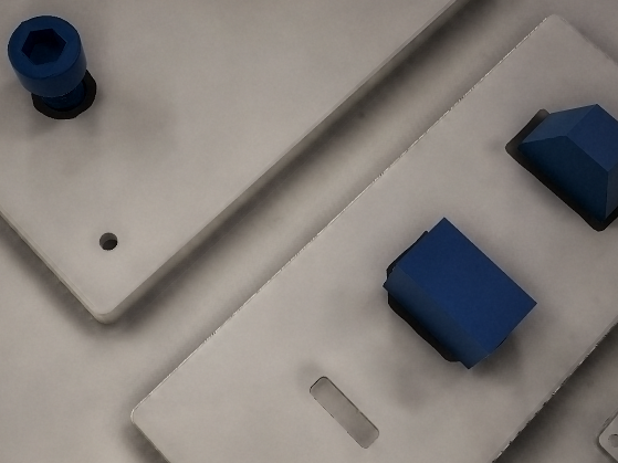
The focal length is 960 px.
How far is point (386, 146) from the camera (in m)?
0.196
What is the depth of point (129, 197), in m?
0.180
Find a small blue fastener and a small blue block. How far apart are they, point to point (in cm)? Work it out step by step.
Small blue fastener: at (45, 48), depth ≈ 17.6 cm
Small blue block: at (578, 156), depth ≈ 17.2 cm
Offset across the image ≈ 9.8 cm
Depth offset = 17.6 − 17.2 = 0.4 cm
Straight-line distance = √(offset across the image² + depth offset²) = √(9.8² + 0.4²) = 9.8 cm
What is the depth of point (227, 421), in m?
0.166
